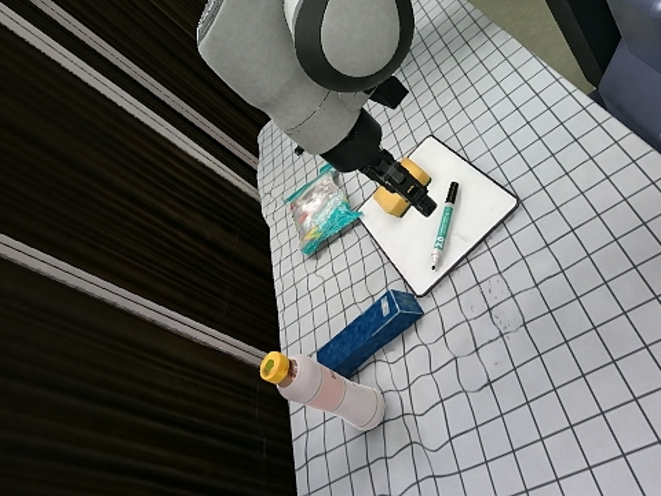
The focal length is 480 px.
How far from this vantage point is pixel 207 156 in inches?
56.60

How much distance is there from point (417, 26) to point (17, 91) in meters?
0.98

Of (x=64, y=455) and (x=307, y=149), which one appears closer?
(x=307, y=149)

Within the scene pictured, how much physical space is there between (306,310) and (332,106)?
565mm

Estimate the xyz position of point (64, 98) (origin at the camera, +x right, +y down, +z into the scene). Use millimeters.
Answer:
(-653, -367, 1205)

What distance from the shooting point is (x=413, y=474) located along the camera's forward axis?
662 millimetres

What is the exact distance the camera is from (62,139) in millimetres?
1219

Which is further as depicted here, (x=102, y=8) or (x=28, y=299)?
(x=102, y=8)

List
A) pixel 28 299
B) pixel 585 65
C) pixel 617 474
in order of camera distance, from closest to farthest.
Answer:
pixel 617 474
pixel 28 299
pixel 585 65

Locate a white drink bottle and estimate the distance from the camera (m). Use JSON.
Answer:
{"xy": [364, 403], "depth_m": 0.719}

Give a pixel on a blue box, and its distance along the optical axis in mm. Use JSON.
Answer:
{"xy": [338, 358], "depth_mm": 805}

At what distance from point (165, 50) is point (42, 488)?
1531 mm

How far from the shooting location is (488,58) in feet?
3.23

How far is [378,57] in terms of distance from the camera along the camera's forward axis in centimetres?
38.6

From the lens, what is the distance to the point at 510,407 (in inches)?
24.26

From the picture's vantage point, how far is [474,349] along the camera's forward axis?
688 millimetres

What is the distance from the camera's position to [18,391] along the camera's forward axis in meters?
0.68

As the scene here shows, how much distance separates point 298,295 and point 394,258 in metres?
0.26

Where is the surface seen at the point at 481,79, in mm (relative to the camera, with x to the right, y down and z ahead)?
(304, -339, 968)

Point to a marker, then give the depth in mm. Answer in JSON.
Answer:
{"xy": [444, 223], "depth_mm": 818}
